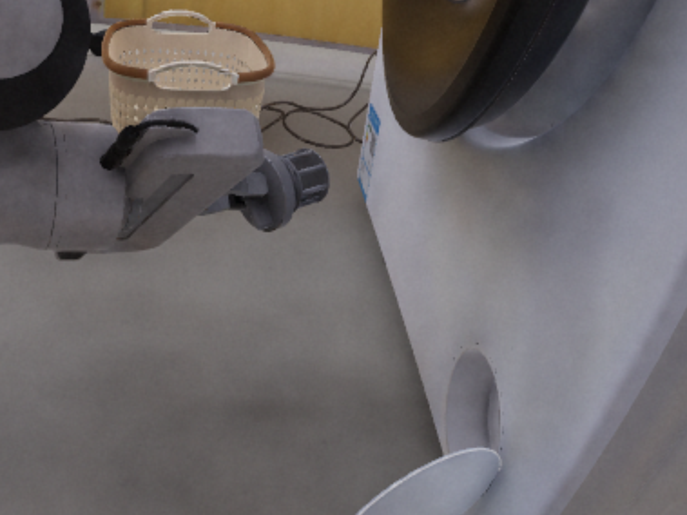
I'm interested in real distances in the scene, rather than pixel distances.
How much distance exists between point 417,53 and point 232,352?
306 mm

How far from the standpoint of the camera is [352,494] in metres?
0.465

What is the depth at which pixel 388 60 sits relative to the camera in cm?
52.9

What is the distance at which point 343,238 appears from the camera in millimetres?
777

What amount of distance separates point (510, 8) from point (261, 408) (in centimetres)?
37.8

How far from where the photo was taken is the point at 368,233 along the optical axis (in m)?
0.798

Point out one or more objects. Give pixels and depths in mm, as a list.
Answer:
- gray drain filter (294, 191): 500 mm
- beige laundry basket (240, 86): 781 mm

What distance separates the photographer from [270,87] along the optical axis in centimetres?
120.9

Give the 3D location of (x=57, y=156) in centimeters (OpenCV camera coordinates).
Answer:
(-17.6, -6.1, 36.7)

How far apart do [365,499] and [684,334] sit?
0.285m

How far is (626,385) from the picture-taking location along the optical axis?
268 millimetres

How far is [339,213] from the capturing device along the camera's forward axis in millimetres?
829

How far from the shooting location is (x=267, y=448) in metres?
0.487

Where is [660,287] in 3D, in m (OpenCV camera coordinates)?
(0.132, 0.014, 0.246)
